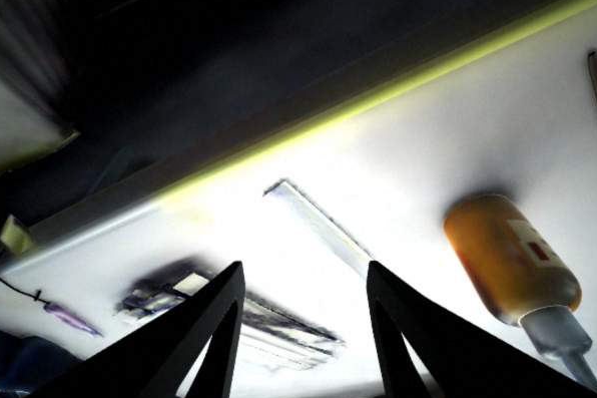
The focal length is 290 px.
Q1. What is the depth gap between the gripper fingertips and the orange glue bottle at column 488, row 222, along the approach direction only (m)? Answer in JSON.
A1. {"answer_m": 0.130}

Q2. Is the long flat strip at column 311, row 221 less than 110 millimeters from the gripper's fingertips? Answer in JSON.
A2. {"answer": false}

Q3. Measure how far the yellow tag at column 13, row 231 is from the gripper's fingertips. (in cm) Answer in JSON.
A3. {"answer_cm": 37.4}

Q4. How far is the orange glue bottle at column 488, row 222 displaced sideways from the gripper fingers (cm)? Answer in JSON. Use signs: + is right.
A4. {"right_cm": 16.2}

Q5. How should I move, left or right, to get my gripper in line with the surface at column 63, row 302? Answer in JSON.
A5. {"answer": "left"}

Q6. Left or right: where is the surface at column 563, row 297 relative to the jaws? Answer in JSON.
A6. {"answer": "right"}

